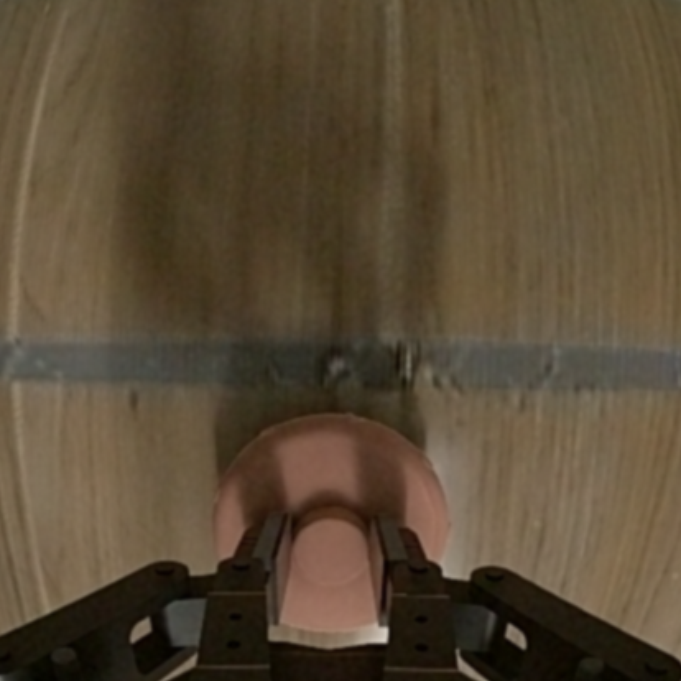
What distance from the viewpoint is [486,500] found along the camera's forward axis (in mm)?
187

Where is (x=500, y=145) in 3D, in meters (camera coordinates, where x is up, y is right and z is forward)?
(0.085, 0.069, 0.185)

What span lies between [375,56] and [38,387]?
21.3 cm

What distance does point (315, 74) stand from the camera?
18.5 centimetres

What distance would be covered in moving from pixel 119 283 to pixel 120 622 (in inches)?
5.71

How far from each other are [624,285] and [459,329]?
0.270ft

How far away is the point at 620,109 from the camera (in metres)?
0.185

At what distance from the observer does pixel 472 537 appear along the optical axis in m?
0.188

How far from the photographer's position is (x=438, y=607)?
0.262 feet

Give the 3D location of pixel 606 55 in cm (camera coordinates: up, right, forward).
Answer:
(14.7, 13.4, 18.5)

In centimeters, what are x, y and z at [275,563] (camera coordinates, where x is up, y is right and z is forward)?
(-5.8, -1.7, 11.3)

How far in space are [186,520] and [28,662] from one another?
13.3cm

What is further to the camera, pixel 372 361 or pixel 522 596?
pixel 372 361

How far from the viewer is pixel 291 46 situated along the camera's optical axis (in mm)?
185

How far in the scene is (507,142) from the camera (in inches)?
7.30

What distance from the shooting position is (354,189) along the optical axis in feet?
0.609

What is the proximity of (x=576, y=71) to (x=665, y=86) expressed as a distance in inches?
2.25

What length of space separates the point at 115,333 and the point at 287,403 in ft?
0.262

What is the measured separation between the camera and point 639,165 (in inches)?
7.30

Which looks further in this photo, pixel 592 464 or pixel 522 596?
pixel 592 464
